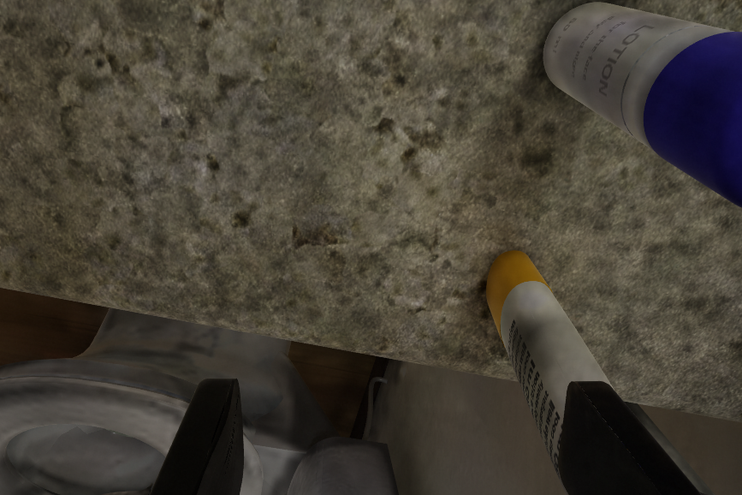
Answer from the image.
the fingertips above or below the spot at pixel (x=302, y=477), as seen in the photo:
above
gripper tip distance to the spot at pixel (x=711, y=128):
0.09 m
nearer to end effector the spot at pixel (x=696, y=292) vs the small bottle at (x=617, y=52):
the small bottle at (x=617, y=52)
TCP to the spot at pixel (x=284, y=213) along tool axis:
0.15 m
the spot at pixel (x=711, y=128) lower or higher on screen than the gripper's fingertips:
higher
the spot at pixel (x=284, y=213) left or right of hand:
left
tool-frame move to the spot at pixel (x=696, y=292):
0.16 m to the right, then 0.04 m down, then 0.16 m forward
